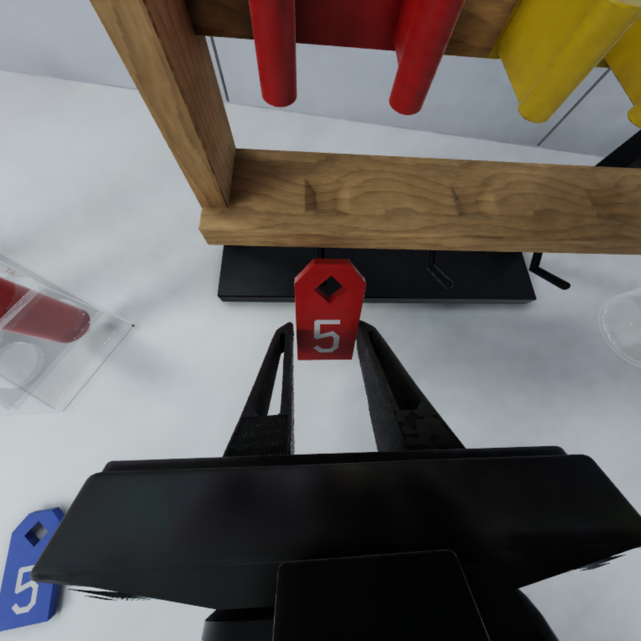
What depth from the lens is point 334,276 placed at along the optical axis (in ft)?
0.313

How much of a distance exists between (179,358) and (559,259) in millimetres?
391

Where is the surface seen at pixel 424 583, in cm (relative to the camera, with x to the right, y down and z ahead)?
(1.3, 3.2, 2.9)

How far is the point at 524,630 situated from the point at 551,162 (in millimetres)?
449

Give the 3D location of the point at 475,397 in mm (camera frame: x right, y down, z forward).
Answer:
(133, 66, 204)

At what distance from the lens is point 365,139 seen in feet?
0.953

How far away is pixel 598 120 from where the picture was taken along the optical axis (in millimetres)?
276

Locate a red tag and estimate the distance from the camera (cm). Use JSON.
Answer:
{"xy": [317, 333], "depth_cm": 11.6}

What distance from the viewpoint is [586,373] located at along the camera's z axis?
8.54 inches

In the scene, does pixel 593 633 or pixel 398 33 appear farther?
pixel 593 633

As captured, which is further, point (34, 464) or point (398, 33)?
point (34, 464)

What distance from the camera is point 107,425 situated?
0.180m

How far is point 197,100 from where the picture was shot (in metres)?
0.064

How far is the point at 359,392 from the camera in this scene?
0.652 ft

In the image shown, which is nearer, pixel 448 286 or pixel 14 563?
pixel 448 286

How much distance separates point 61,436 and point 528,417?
370 mm

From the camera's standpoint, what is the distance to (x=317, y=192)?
0.324 ft

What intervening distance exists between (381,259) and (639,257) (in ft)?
0.980
